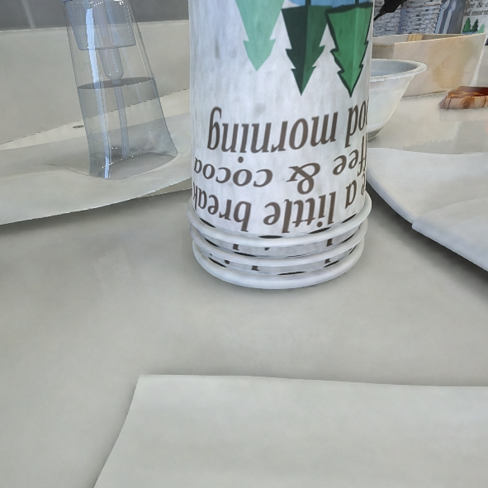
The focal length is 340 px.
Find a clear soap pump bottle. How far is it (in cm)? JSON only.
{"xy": [108, 43], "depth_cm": 22.2}
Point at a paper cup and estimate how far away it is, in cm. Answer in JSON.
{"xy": [476, 10], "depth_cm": 84.9}
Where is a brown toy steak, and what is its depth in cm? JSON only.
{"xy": [455, 97], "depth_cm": 38.5}
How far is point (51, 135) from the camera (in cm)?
42.1
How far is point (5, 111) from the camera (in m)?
0.40
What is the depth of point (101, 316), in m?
0.14
